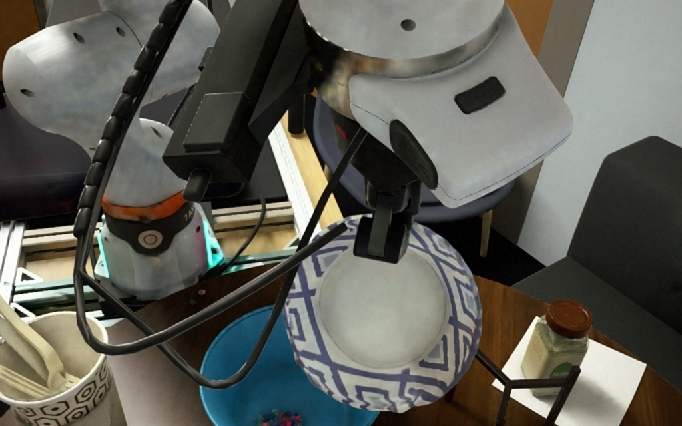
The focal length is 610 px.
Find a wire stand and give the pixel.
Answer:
(528, 384)

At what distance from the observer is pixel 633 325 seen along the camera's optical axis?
162.9 cm

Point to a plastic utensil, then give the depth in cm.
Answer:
(36, 392), 49.2 cm

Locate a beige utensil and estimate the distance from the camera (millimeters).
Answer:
(22, 331), 488 millimeters

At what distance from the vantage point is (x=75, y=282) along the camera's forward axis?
30.3cm

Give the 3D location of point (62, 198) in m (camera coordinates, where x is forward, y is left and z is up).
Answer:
(0.985, 0.453, 0.024)

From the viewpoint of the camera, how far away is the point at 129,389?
624mm

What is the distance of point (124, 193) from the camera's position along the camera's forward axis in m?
0.75

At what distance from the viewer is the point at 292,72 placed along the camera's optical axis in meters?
0.30

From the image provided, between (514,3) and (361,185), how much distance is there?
832 millimetres

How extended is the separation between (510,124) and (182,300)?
56.3 centimetres

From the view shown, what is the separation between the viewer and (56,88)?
60.2 cm

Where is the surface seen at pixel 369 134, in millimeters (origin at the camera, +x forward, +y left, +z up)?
(294, -14, 38)

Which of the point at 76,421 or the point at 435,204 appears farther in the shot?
the point at 435,204

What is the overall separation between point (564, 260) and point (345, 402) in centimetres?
154.3

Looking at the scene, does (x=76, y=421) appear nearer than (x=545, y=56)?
Yes

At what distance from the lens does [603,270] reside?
176.0cm

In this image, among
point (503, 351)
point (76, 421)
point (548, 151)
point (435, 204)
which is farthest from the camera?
point (435, 204)

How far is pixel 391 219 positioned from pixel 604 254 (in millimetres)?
1521

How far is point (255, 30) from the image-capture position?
31.5 centimetres
